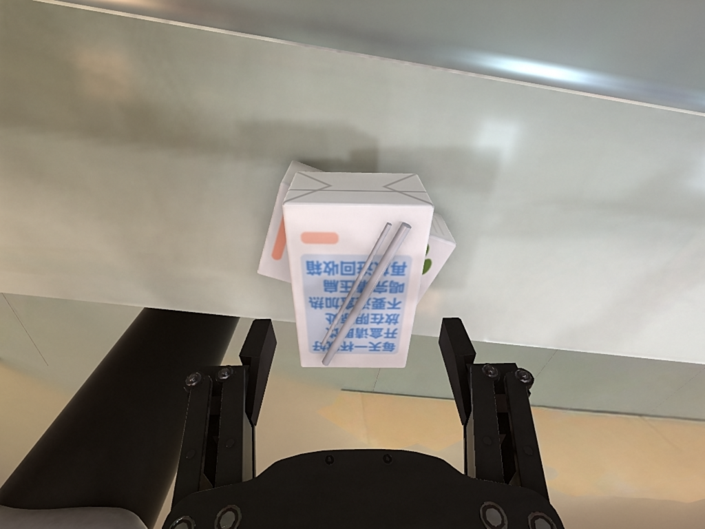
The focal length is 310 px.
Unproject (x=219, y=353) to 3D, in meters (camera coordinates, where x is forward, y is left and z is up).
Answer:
(0.432, 0.184, -0.122)

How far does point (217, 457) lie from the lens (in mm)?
84

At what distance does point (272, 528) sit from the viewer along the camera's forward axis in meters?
0.070

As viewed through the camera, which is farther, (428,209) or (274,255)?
(274,255)

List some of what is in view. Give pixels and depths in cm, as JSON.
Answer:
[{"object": "milk carton", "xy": [365, 225], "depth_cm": 13.1}]

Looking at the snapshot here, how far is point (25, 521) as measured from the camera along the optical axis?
221 millimetres

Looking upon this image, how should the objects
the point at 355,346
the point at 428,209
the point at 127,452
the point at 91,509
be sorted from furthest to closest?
the point at 127,452 → the point at 91,509 → the point at 355,346 → the point at 428,209

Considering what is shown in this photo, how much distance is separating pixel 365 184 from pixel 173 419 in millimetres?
335

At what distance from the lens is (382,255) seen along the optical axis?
0.458ft

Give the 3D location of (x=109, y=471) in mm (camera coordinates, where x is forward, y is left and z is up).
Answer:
(267, 207, -176)

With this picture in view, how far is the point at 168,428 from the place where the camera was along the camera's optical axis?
1.054 ft

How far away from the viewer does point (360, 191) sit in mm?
137

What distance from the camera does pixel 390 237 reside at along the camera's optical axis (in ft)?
0.441

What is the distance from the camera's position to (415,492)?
75mm

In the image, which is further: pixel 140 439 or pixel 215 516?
pixel 140 439

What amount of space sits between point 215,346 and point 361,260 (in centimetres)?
36.0

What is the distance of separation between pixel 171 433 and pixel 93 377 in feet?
0.349

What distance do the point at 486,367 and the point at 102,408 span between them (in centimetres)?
35.8
